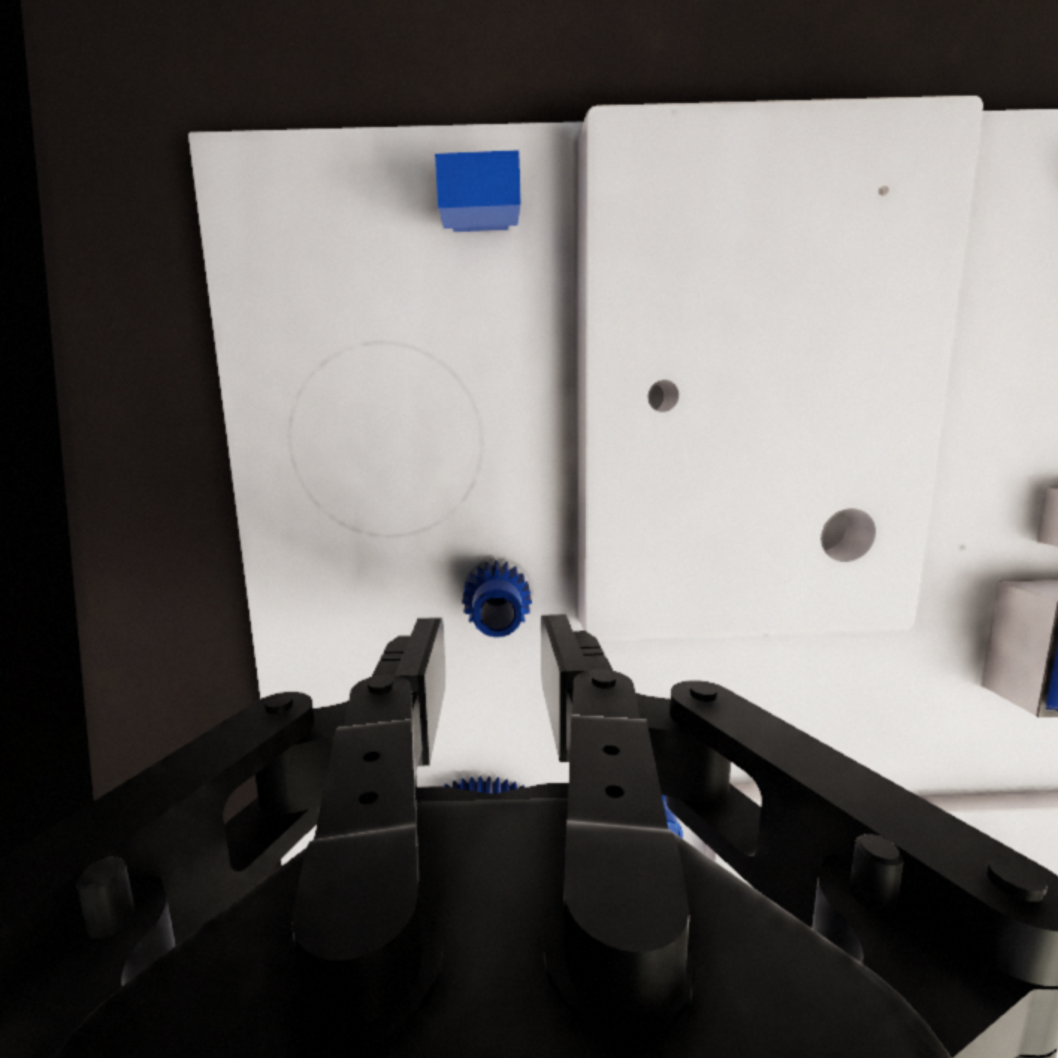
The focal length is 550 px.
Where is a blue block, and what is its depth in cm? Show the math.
Pixel: (466, 181)
Opposite edges: (437, 193), (520, 189)
Apparent size = √((520 − 437)² + (193 − 189)²) = 83 px
True size ≈ 2.1 cm
Depth = focal length × true size / apparent size = 550 × 2.1 / 83 = 13.9 cm
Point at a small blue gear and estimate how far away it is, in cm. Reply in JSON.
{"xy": [519, 588], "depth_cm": 17.5}
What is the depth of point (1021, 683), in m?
0.181
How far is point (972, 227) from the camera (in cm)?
16.5
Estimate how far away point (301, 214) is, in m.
0.162
